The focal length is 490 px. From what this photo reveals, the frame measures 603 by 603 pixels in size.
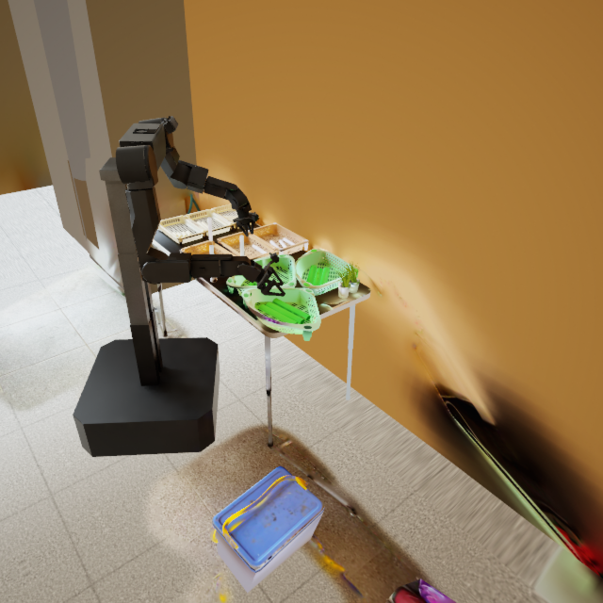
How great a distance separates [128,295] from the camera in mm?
2048

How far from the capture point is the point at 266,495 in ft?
6.000

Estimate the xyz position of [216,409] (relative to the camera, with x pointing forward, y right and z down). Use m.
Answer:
(2.422, -0.422, 0.534)

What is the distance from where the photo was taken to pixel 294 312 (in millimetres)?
2046

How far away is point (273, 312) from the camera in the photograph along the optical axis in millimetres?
2030

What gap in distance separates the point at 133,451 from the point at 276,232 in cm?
133.9

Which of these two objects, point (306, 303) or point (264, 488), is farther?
point (306, 303)

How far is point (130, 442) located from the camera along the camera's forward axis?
2186 mm

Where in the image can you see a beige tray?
(265, 233)

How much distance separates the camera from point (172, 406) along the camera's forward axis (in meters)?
2.210

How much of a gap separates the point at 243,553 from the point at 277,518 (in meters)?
0.170

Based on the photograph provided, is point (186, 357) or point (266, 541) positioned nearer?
point (266, 541)

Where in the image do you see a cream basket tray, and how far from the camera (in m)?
(215, 225), 2.796 m

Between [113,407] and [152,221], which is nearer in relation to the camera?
[152,221]

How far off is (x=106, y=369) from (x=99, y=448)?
15.41 inches

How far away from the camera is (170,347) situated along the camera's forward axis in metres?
2.571

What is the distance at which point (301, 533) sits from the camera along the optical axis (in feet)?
5.753

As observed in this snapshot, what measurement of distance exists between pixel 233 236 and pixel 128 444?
1.134 metres

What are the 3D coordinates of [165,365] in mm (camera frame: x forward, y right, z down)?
(2449, -681, 318)
